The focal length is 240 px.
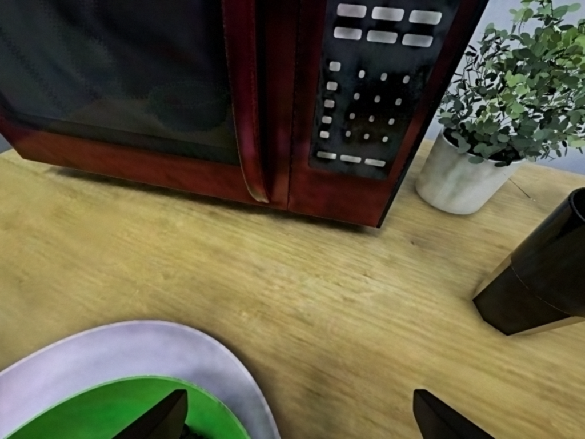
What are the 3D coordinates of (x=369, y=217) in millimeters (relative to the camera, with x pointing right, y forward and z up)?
(86, 264, 2)

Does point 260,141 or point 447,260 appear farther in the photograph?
point 447,260

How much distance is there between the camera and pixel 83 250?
0.266 metres

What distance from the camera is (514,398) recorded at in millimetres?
192

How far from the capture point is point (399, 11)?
144 mm

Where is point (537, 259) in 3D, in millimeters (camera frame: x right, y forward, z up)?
(181, 175, -29)

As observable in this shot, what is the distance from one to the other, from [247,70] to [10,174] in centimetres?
43.0

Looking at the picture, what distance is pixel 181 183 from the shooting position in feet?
0.953

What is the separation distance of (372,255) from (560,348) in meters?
0.183

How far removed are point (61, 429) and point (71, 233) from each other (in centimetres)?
22.7

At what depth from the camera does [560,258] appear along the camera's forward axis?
16.0cm

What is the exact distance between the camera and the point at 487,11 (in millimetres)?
375

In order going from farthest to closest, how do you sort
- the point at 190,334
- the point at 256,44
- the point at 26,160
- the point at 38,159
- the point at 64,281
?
the point at 26,160
the point at 38,159
the point at 64,281
the point at 190,334
the point at 256,44

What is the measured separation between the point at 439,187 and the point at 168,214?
0.363 m

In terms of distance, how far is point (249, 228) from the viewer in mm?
299

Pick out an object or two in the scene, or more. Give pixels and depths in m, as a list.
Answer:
- green plant (485, 162): 0.269 m

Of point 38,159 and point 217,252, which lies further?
point 38,159

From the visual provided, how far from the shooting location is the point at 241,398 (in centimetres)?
17.5
